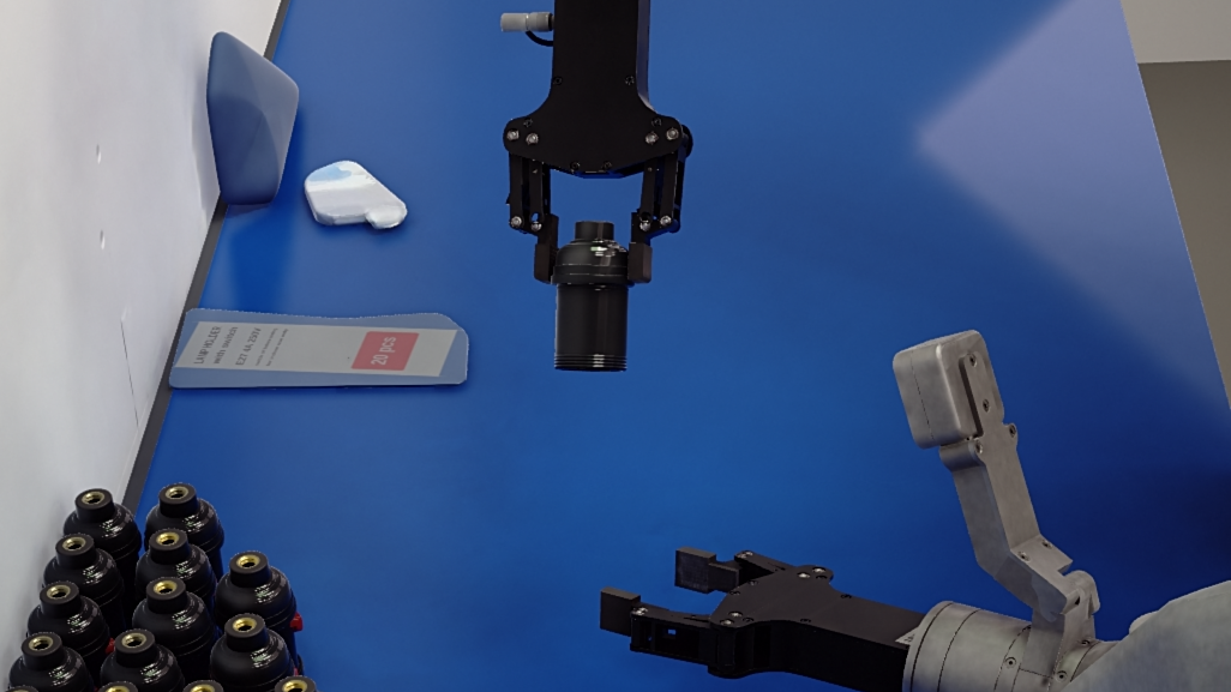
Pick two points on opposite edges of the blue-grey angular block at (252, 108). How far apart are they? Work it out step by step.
True span ≈ 10.4 cm
Endpoints: (252, 49), (252, 205)
Span in the image = 205 - 49 = 156 px
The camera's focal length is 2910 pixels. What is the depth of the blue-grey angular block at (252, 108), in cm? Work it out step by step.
Distance from the camera = focal length * true span / span in the image = 2910 * 10.4 / 156 = 194.0 cm
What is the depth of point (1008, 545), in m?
1.213
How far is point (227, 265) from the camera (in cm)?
184.3
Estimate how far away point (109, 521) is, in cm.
148.0
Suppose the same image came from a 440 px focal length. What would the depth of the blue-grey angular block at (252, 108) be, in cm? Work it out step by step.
Distance from the camera = focal length * true span / span in the image = 440 * 10.4 / 156 = 29.3 cm
